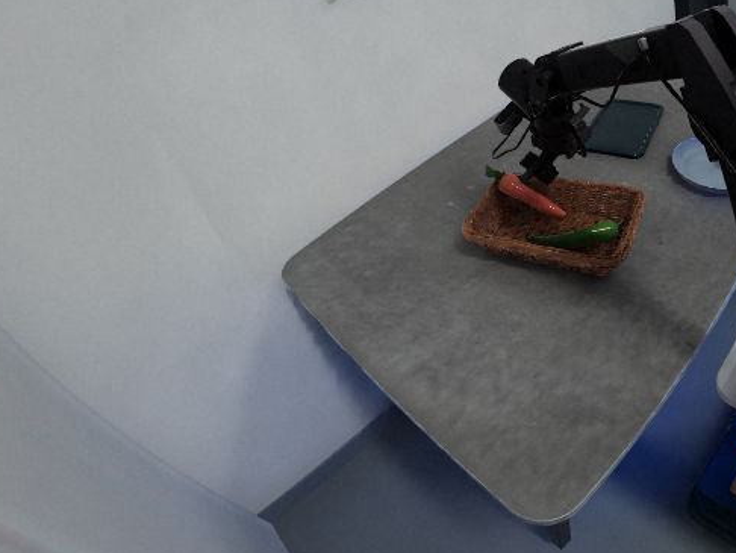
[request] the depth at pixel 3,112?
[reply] About 0.560 m
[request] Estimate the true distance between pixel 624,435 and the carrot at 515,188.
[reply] About 0.476 m
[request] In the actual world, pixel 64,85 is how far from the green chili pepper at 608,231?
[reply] About 0.950 m
